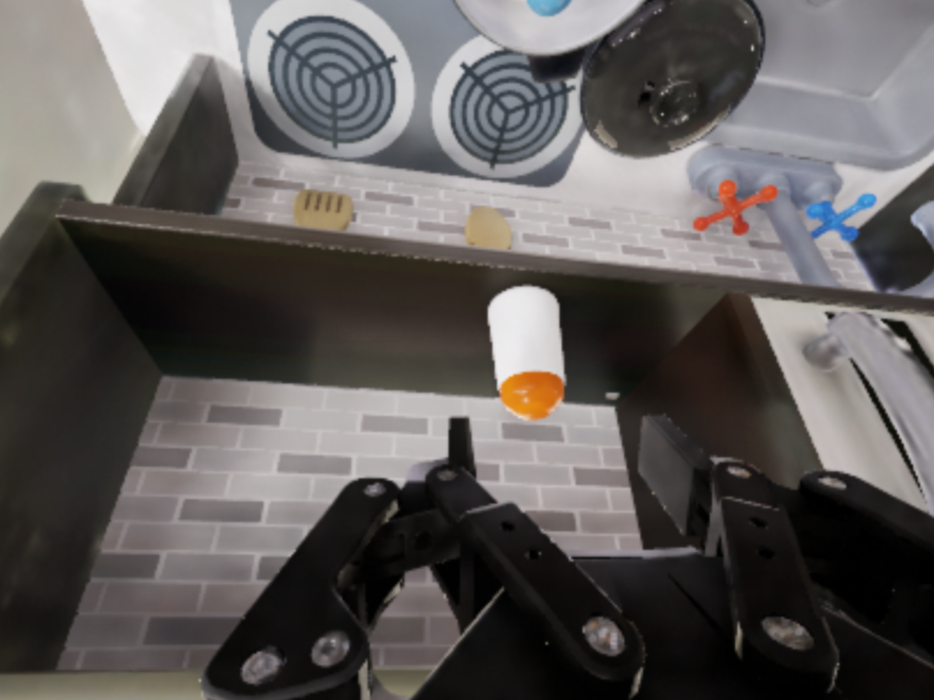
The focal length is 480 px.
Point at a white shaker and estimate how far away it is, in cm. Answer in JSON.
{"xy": [523, 313], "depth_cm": 21.4}
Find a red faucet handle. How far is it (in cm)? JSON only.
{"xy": [731, 206], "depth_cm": 37.1}
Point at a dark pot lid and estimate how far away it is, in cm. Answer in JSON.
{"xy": [690, 72], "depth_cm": 32.1}
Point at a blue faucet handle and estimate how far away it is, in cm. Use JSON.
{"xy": [847, 232], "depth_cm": 39.2}
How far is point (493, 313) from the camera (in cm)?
22.6
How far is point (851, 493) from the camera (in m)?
0.106
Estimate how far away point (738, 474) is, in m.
0.117
